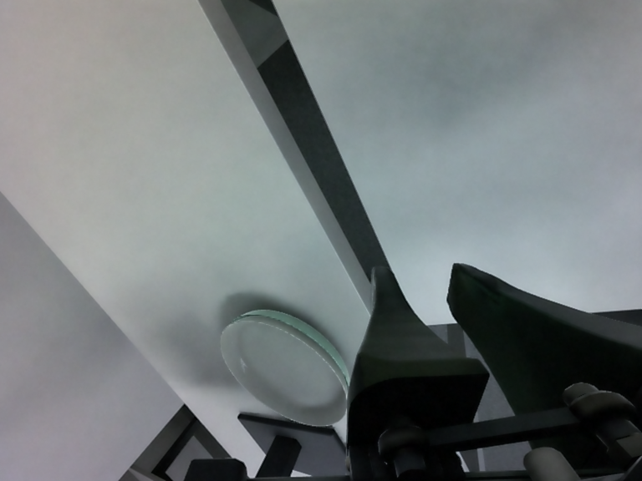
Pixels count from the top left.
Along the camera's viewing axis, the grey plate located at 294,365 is 320 millimetres out.
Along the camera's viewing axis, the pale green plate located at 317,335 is 277 millimetres out.
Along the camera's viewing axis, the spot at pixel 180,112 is 231 millimetres out.
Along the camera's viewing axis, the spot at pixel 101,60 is 240 millimetres out.
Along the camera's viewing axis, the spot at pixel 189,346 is 454 millimetres out.
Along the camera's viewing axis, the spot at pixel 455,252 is 192 millimetres out.
